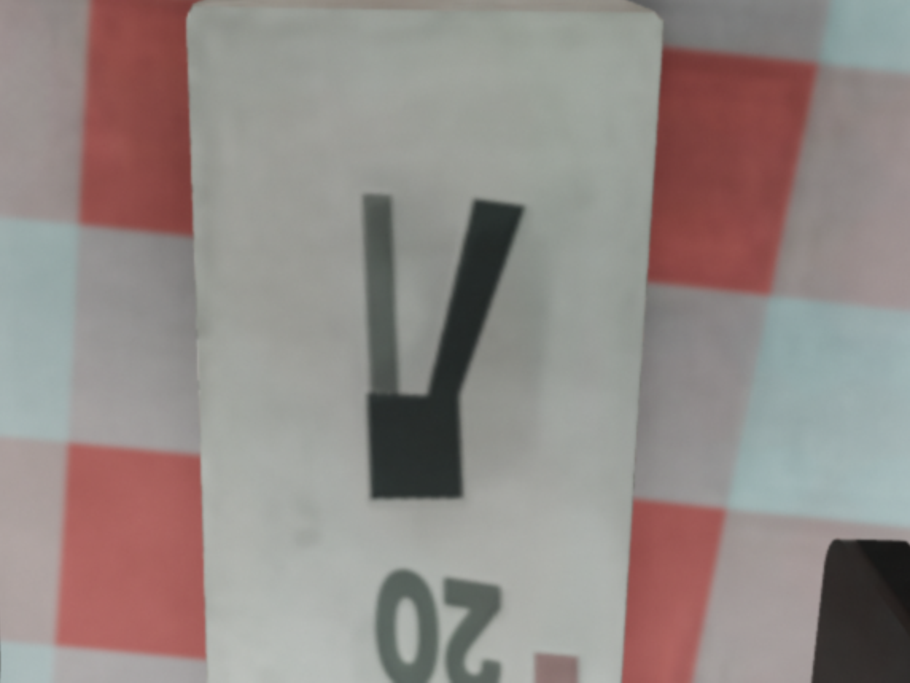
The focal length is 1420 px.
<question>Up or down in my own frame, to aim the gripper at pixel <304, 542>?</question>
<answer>down</answer>
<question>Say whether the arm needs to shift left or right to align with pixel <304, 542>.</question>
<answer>left</answer>
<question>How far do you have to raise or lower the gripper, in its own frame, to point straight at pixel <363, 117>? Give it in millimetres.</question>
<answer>45 millimetres up</answer>
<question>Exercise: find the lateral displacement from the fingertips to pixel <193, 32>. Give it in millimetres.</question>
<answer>28 millimetres left</answer>
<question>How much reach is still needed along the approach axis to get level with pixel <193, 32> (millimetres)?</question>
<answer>45 millimetres</answer>
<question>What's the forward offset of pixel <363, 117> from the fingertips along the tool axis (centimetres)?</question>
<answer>4.5 centimetres</answer>
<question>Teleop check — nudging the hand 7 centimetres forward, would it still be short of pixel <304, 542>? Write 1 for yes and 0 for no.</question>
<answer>0</answer>
